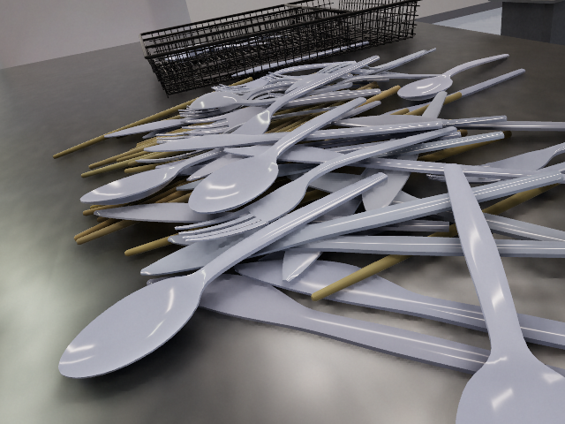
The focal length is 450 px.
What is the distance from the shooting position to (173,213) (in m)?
0.223

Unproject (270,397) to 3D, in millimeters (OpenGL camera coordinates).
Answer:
(-3, -55, -136)

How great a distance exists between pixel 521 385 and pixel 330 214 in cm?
11.0

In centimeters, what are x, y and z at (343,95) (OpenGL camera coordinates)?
(4.7, 8.9, -34.5)

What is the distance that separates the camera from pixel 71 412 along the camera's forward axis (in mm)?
145

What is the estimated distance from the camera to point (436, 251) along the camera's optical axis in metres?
0.162

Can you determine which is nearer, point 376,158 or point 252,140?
point 376,158

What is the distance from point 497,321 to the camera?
12.2 centimetres

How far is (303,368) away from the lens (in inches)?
5.63

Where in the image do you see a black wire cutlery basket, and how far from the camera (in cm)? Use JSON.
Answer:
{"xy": [291, 26], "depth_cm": 49.2}

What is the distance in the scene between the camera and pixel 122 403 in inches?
5.70

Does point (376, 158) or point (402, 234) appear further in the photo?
point (376, 158)

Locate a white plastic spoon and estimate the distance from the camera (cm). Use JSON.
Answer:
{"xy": [425, 90], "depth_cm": 36.0}

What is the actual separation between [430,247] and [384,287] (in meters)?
0.022

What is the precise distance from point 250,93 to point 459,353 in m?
0.302

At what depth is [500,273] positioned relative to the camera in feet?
0.442

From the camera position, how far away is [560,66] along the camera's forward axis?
364 millimetres

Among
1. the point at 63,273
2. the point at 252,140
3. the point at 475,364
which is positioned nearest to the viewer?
the point at 475,364

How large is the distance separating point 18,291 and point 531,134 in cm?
28.4
